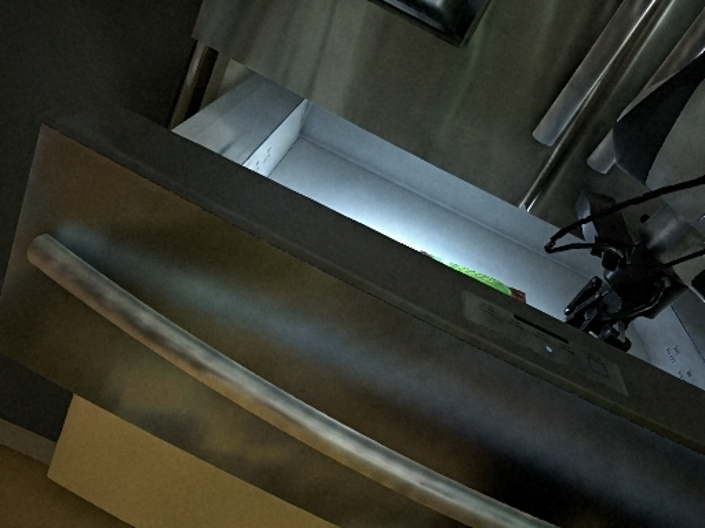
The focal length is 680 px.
| the spot at (33, 74) distance from lens (inches) | 36 |
| the spot at (371, 107) camera range (inches) | 31 |
| the spot at (495, 271) to the spot at (477, 424) dist (inches) | 21 |
| spatial distance the spot at (33, 74) to the spot at (371, 107) (inches) | 19 |
| the spot at (562, 475) distance from lens (inches) | 22 |
| distance from camera to the spot at (477, 424) (inches) | 21 |
| measured depth of the spot at (343, 305) (inches) | 20 |
| the spot at (645, 481) distance to camera (inches) | 22 |
